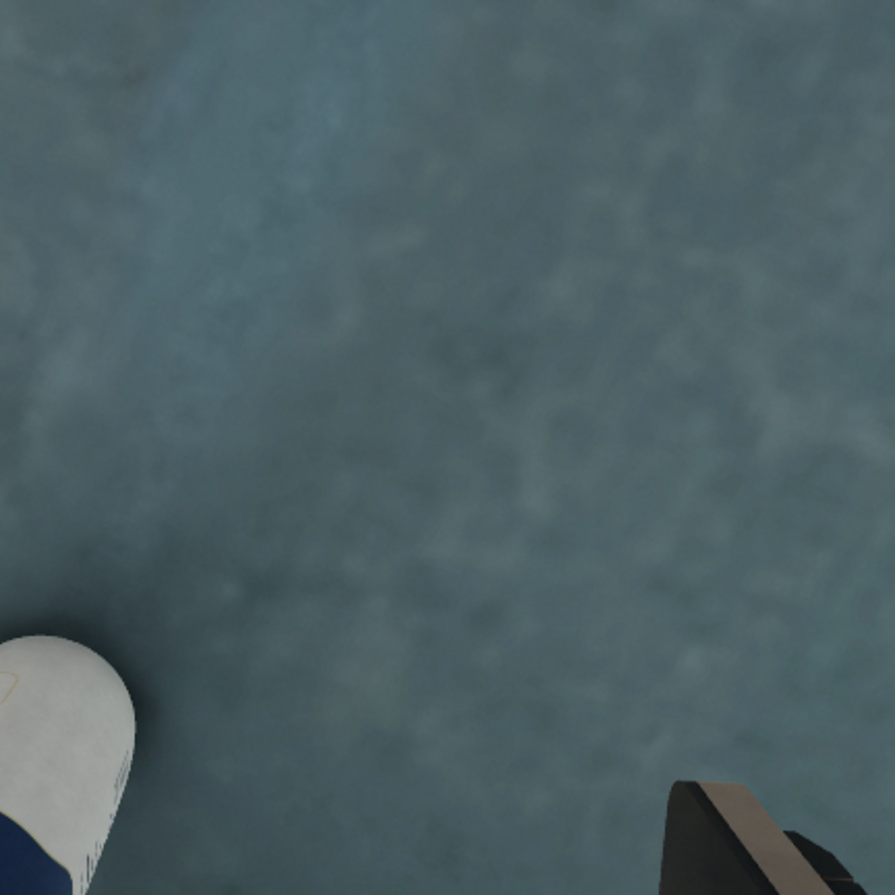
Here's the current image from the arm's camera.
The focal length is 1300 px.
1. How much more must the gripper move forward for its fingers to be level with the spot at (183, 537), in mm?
187 mm.
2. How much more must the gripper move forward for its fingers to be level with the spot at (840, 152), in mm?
191 mm.
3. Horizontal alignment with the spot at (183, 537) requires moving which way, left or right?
Left.
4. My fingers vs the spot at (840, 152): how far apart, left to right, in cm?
Right: 13.6 cm.
